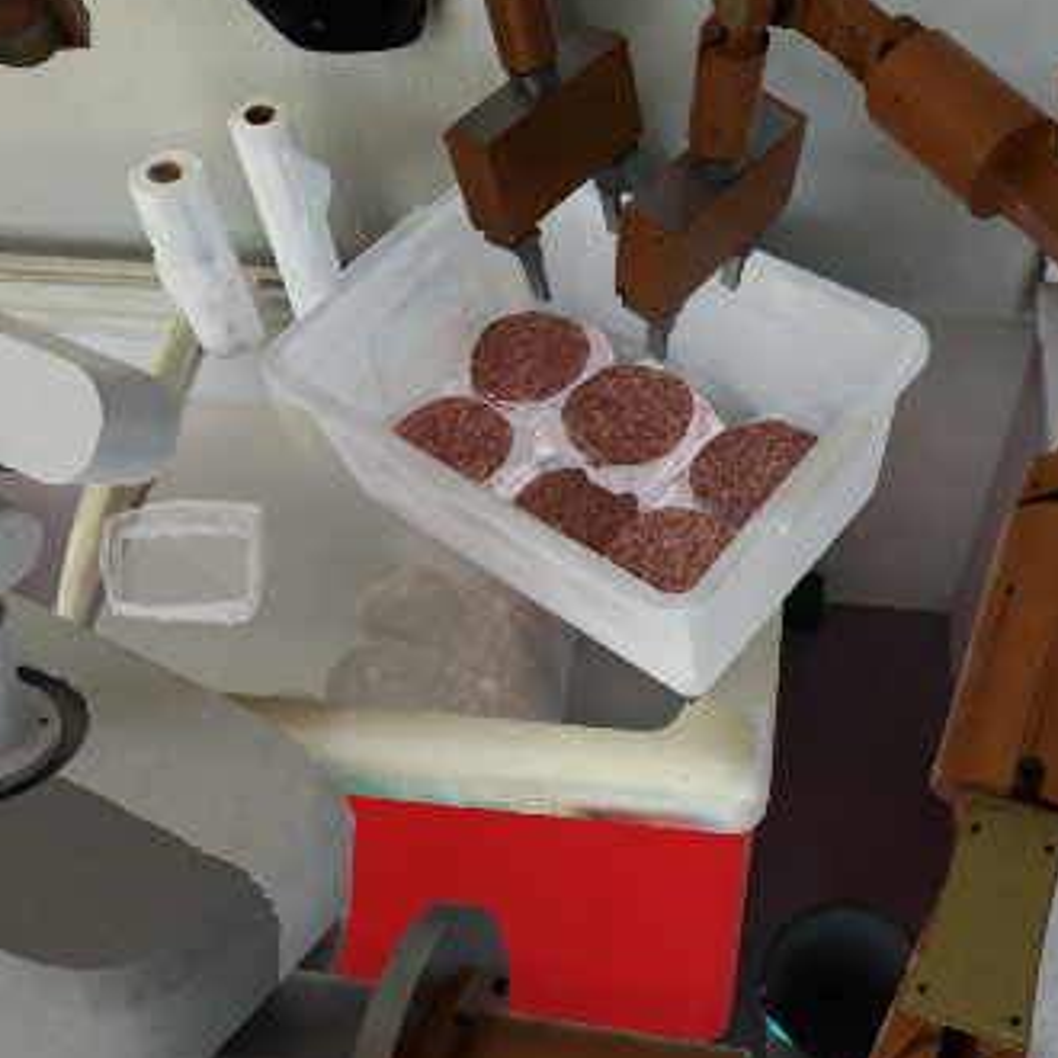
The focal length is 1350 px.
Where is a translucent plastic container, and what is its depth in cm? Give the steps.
Position in the image: (161, 540)
Endpoints: (99, 562), (269, 562)
Apparent size = 269 - 99 = 170 px
Physical size ≈ 15.2 cm
Distance = focal length * physical size / apparent size = 1350 * 15.2 / 170 = 120.7 cm
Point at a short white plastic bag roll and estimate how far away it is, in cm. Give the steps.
Position in the image: (161, 200)
Endpoints: (153, 154), (235, 358)
Apparent size = sqrt((235 - 153)^2 + (358 - 154)^2) = 220 px
Physical size ≈ 21.9 cm
Distance = focal length * physical size / apparent size = 1350 * 21.9 / 220 = 134.4 cm
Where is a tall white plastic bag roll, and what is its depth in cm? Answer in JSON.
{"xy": [299, 232], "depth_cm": 128.5}
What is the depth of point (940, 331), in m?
1.654
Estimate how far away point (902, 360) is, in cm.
104.4
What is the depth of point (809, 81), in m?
1.389
